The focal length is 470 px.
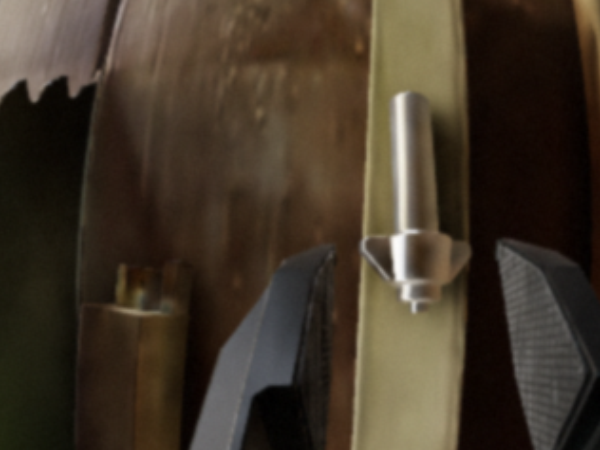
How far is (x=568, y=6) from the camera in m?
0.187

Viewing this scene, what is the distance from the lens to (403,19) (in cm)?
14.5

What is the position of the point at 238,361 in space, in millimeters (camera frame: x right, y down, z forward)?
(-10, 21, 70)

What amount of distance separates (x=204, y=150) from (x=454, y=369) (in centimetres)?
15.6

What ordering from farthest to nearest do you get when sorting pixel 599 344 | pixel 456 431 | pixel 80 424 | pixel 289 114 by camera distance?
pixel 289 114, pixel 80 424, pixel 456 431, pixel 599 344

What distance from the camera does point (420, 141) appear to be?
0.125 metres

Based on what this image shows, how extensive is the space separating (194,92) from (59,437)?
19.0cm

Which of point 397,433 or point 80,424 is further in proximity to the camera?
point 80,424

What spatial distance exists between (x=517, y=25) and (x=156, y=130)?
188 millimetres

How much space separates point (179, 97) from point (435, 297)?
6.93 inches

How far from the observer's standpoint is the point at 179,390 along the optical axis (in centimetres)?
20.1

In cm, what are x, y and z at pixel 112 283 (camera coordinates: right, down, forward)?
(-9.7, 2.9, 22.5)

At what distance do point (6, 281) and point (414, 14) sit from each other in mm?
201

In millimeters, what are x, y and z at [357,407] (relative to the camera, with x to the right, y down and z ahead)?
(16, 53, 128)

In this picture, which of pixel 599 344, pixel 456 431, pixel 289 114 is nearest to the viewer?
pixel 599 344

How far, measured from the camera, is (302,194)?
206mm

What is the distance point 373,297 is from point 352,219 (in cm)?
7.0

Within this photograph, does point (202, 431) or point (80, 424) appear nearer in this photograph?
point (202, 431)

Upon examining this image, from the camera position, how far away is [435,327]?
0.126m

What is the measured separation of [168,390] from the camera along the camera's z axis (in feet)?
0.628

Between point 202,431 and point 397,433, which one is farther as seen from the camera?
point 397,433

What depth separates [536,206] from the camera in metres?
0.178

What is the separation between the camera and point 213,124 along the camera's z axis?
22.4cm
